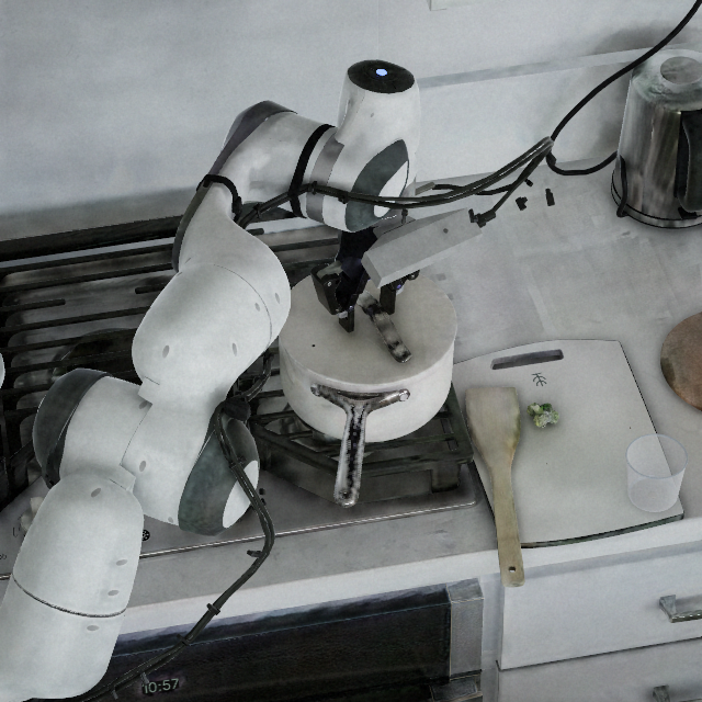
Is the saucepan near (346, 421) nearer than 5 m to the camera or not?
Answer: yep
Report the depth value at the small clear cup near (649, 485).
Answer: 2.80 m
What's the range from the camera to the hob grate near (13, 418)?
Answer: 2.91 m
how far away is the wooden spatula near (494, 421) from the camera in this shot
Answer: 2.93 m
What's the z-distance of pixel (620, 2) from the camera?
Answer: 3.15 m
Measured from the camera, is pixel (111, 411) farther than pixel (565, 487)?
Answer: nope
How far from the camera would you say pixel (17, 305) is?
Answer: 3.04 m
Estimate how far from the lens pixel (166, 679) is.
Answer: 2.87 m
